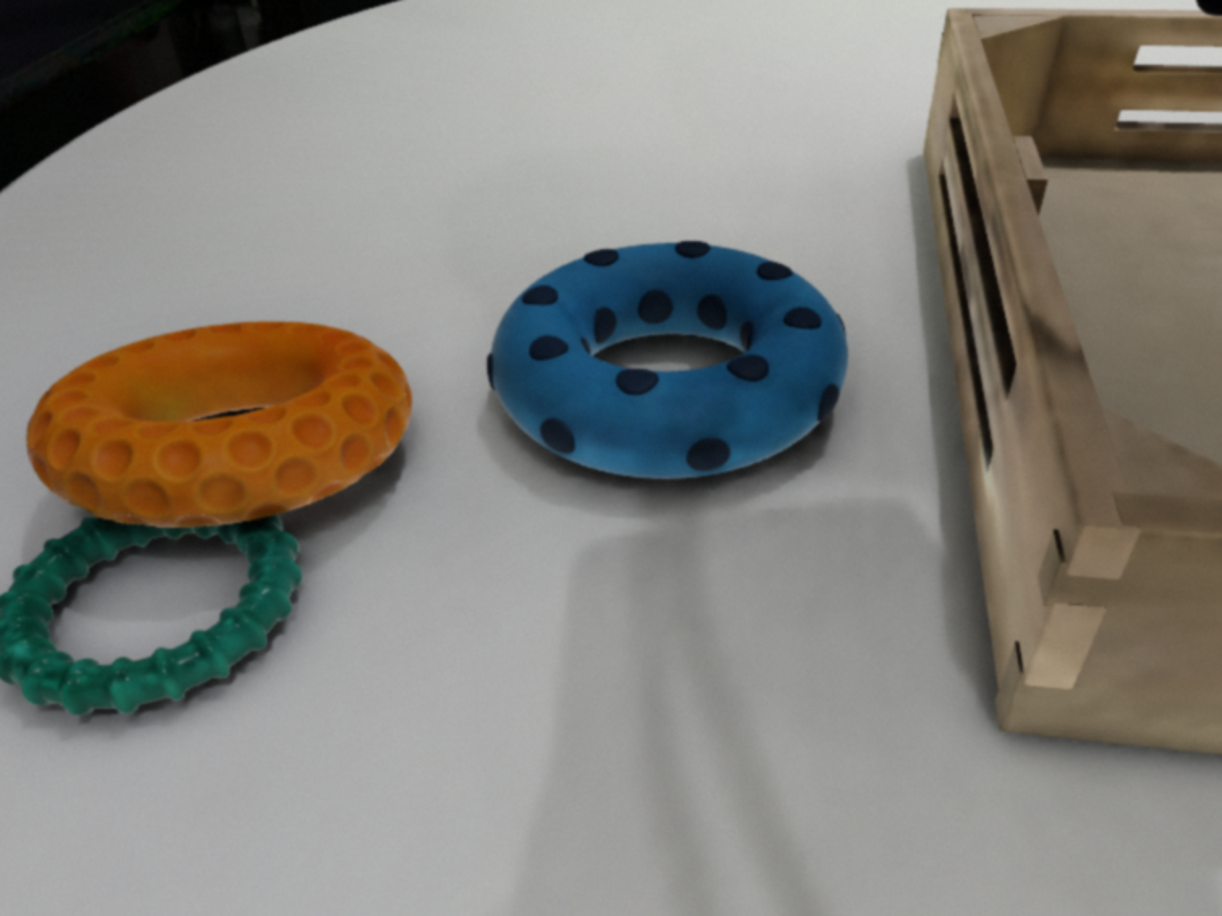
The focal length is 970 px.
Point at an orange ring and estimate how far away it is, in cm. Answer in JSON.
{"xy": [125, 445], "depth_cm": 20.6}
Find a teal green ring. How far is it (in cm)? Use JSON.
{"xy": [21, 641], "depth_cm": 19.6}
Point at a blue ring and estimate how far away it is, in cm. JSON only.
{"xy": [696, 434], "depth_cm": 22.9}
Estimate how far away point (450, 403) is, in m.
0.28
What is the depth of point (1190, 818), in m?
0.17
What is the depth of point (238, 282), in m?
0.33
